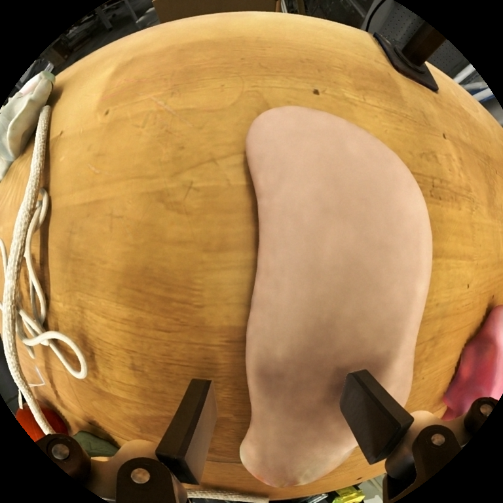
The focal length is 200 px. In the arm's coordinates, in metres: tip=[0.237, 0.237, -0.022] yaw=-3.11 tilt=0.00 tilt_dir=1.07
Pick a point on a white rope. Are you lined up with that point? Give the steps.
White rope: at (33, 192)
Where the gripper would land: (278, 381)
Gap right in the image ≈ -0.183 m
Gap up in the image ≈ 0.100 m
Image right, in the arm's axes = (cos(yaw), sin(yaw)) = (cos(-3.11), sin(-3.11)) = (-1.000, -0.032)
Image up, in the arm's axes = (-sin(yaw), cos(yaw)) = (0.032, -1.000)
Move = gap right × image right + gap up × image up = -0.183 × (-1.000, -0.032) + 0.100 × (0.032, -1.000) = (0.186, -0.094) m
Goal = tip + move = (0.237, 0.237) + (0.186, -0.094) = (0.423, 0.143) m
Length of the move = √(0.186² + (-0.094)²) = 0.208 m
Lined up (within 0.02 m)? 0.208 ≥ 0.02, so no
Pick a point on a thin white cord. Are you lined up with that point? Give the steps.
Thin white cord: at (34, 227)
Where the gripper would land: (278, 381)
Gap right in the image ≈ -0.178 m
Gap up in the image ≈ 0.072 m
Image right, in the arm's axes = (cos(yaw), sin(yaw)) = (cos(-3.11), sin(-3.11)) = (-1.000, -0.032)
Image up, in the arm's axes = (-sin(yaw), cos(yaw)) = (0.032, -1.000)
Move = gap right × image right + gap up × image up = -0.178 × (-1.000, -0.032) + 0.072 × (0.032, -1.000) = (0.180, -0.066) m
Goal = tip + move = (0.237, 0.237) + (0.180, -0.066) = (0.417, 0.171) m
Length of the move = √(0.180² + (-0.066)²) = 0.192 m
Lined up (within 0.02 m)? 0.192 ≥ 0.02, so no
